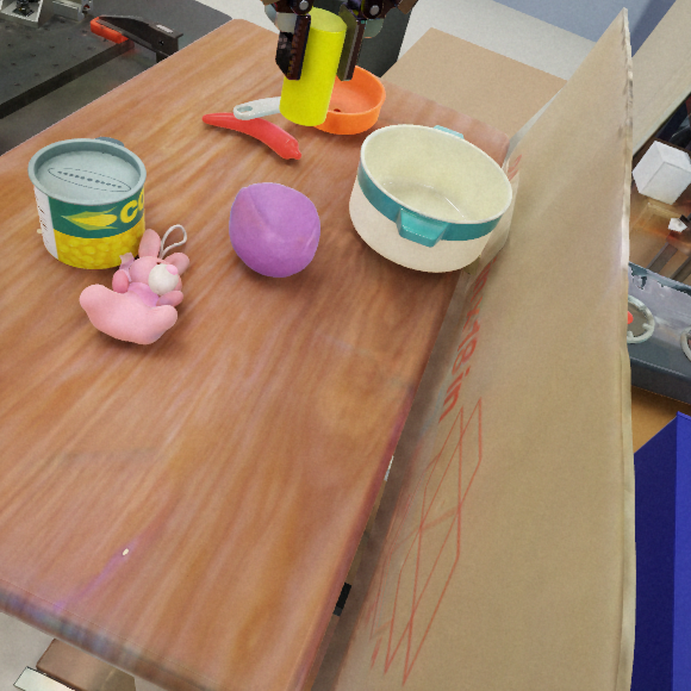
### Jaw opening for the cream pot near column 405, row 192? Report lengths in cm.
about 11.5 cm

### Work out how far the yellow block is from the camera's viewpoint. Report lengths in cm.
about 32.8 cm

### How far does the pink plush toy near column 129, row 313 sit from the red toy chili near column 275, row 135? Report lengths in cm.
about 23.8 cm

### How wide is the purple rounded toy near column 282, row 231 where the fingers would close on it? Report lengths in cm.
about 6.2 cm

